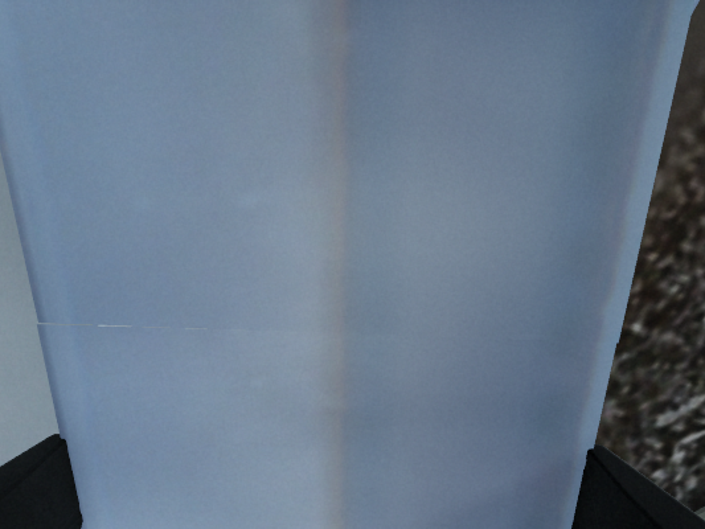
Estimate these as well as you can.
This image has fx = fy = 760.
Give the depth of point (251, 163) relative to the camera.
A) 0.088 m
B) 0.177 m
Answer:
A
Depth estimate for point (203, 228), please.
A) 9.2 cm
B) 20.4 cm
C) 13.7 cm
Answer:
A
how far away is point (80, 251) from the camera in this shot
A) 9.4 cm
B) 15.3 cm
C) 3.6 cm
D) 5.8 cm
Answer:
A
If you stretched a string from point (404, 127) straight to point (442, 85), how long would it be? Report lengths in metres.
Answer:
0.006 m.
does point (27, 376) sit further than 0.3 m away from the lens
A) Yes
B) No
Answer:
B
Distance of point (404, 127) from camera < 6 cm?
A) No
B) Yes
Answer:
A
